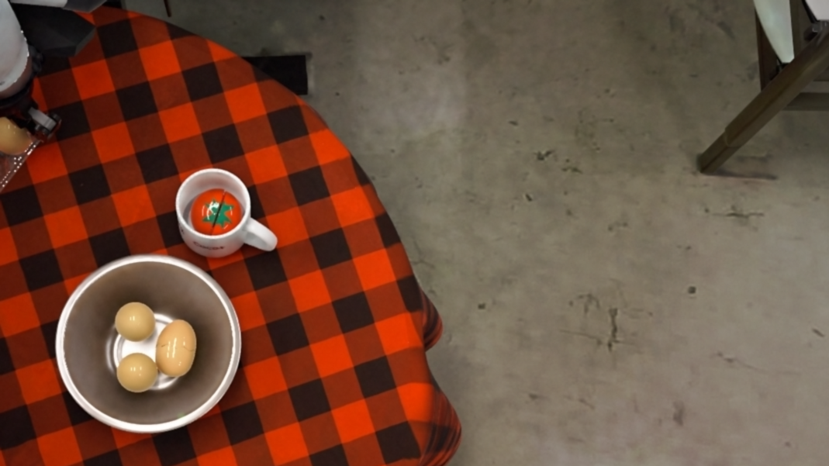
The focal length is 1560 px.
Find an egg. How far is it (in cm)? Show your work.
Location: (138, 315)
Endpoints: (115, 322), (155, 322)
Apparent size = 155 − 115 = 40 px
Physical size ≈ 4.4 cm
Distance from the camera = focal length × physical size / apparent size = 1560 × 4.4 / 40 = 171.6 cm
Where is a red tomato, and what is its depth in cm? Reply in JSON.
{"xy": [198, 219], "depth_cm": 178.2}
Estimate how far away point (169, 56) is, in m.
1.87
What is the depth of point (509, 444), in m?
2.58
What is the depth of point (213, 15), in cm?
265.1
